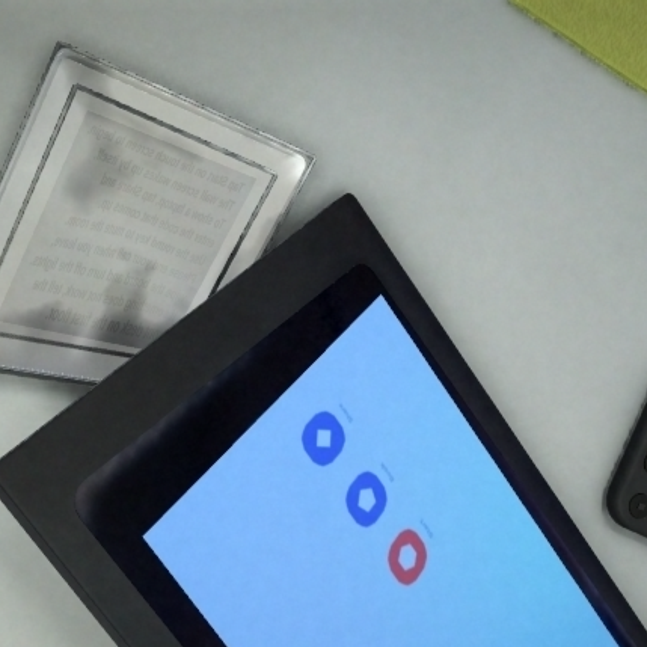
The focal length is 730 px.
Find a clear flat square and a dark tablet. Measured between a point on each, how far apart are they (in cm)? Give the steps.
Clear flat square: at (159, 183), depth ≈ 31.3 cm
Dark tablet: at (433, 585), depth ≈ 29.2 cm
Offset in the image plane ≈ 19.9 cm
Depth offset = 31.3 - 29.2 = 2.1 cm
Straight-line distance = sqrt(offset in the image plane^2 + depth offset^2) = sqrt(19.9^2 + 2.1^2) = 20.0 cm
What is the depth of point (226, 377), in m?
0.265
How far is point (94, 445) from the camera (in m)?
0.232
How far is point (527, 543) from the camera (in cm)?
32.8
